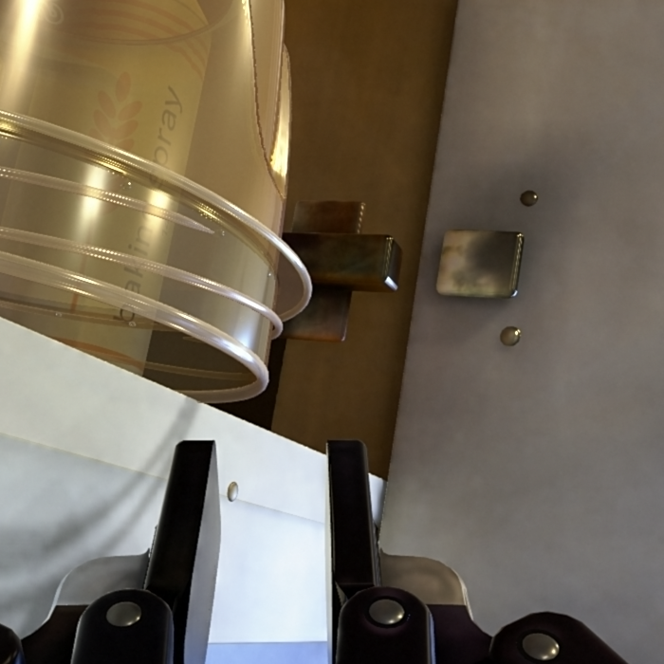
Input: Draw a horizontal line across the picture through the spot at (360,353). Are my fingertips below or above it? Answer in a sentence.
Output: In the picture, the fingertips are below the spot at (360,353).
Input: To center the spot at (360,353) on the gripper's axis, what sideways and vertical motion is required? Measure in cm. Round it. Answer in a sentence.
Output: The gripper should go 2 cm to the right and 6 cm down.
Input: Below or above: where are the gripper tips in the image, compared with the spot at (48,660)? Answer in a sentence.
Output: The gripper tips appear above the spot at (48,660) in the image.
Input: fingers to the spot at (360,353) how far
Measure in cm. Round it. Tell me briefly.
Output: Close to 17 cm.
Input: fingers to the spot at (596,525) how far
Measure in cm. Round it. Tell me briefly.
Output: Close to 15 cm.
